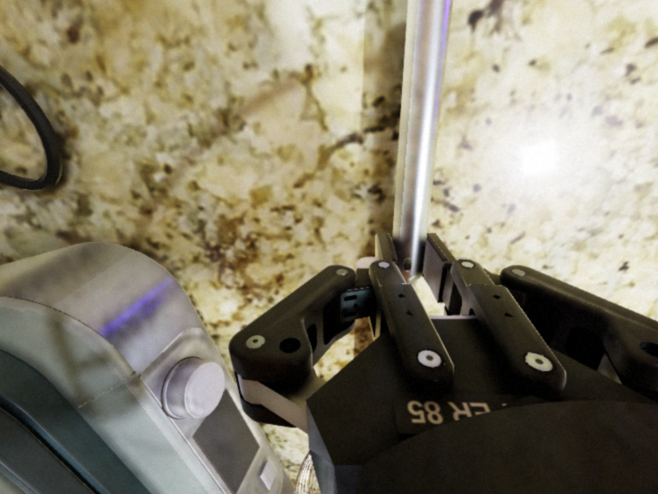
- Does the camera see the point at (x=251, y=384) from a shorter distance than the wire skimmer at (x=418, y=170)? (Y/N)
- Y
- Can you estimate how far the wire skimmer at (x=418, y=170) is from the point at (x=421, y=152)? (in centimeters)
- Close to 0.8cm.
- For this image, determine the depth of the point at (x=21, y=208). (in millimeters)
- It's roughly 190mm from the lens.
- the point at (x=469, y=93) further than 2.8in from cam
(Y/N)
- Y
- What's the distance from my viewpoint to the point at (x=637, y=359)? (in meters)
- That's 0.077m.
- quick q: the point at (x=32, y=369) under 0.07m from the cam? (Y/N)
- N
